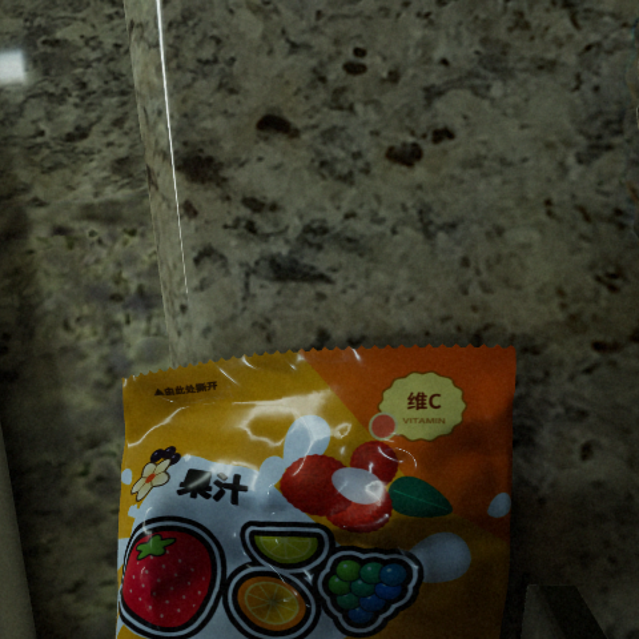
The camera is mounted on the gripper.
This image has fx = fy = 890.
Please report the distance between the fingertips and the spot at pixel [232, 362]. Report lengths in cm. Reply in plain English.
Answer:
6.4 centimetres from the fingertips.
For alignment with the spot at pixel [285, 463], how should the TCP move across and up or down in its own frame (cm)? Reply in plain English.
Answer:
0.8 centimetres right and 0.4 centimetres up.
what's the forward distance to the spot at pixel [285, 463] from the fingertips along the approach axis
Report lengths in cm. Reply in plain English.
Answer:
4.0 centimetres forward.
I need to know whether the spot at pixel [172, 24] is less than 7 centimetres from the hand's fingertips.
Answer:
no
